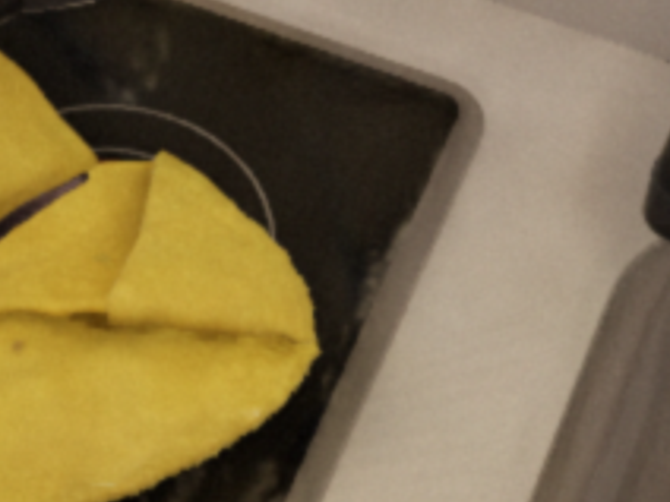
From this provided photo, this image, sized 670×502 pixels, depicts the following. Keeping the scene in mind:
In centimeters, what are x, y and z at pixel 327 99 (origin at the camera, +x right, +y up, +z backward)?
(-0.2, 4.3, -73.9)

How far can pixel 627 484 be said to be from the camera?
0.740m

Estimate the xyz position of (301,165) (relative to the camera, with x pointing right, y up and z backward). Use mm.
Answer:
(-9, 24, -724)

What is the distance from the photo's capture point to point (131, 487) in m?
0.644

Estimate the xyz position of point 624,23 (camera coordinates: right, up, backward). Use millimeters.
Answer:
(84, 66, -758)

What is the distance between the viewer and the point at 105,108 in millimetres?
729

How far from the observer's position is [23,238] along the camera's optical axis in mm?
668

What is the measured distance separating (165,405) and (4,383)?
0.041m

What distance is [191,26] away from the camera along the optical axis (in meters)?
0.749

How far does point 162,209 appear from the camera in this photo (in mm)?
672

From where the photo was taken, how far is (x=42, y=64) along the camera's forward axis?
28.98 inches

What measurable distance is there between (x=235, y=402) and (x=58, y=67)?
13.4 centimetres

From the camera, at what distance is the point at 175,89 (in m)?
0.735

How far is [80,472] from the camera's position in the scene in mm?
642
